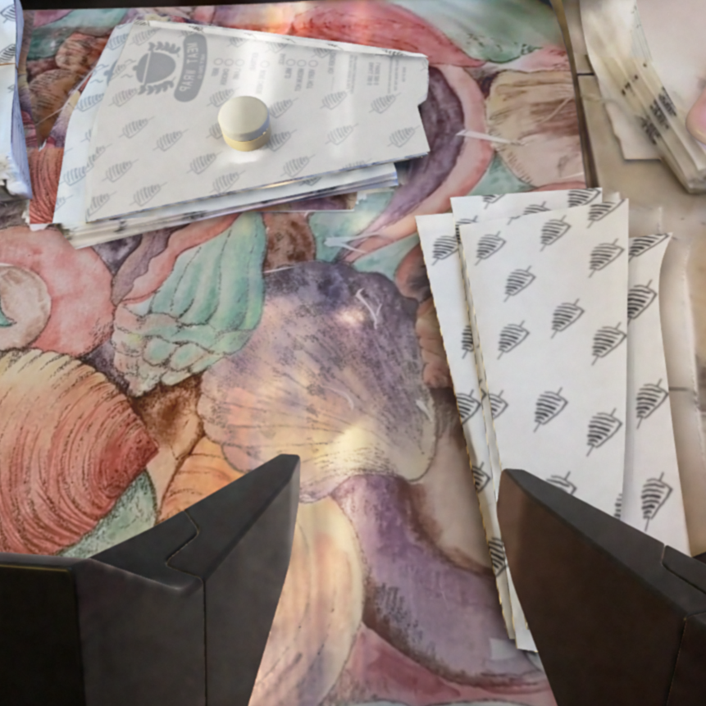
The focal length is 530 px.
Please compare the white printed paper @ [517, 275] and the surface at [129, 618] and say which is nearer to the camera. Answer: the surface at [129, 618]
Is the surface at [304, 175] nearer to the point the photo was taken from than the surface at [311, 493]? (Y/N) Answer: N
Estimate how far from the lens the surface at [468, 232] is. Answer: 37.7 centimetres
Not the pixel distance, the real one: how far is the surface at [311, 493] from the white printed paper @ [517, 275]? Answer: 19.7 centimetres
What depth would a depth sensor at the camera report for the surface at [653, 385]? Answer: 32.2 centimetres
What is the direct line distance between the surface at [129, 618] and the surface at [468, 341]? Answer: 32.3 centimetres
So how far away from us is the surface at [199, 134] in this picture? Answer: 41.6 centimetres
